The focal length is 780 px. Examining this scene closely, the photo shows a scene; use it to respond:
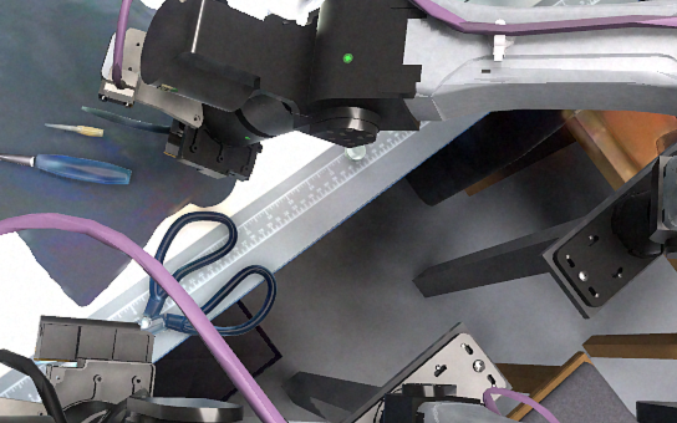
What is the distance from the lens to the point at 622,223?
2.579 ft

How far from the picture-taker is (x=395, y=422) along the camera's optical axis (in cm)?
60.1

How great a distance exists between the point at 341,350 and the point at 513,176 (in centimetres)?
49.8

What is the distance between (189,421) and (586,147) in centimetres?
90.6

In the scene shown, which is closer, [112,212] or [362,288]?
[112,212]

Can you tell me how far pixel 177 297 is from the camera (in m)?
0.30

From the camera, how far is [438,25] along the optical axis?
0.43 metres

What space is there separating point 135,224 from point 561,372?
60.6 cm

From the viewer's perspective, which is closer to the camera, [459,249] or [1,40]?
[1,40]

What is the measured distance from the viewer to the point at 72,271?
0.70 m

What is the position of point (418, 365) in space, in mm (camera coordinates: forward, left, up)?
(746, -76, -146)

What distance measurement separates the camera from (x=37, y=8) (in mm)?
733

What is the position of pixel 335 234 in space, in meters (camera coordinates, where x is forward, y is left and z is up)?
(1.490, 0.006, -0.044)

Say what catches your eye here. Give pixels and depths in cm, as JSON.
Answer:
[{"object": "long thin curved stick", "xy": [135, 125], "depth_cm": 67.3}, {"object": "dark blue handled scissors", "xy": [202, 263], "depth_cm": 71.8}]

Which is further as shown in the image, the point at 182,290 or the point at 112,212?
the point at 112,212

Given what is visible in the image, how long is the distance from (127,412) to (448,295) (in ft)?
4.01

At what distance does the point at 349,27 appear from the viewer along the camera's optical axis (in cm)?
45.2

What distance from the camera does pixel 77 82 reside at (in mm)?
729
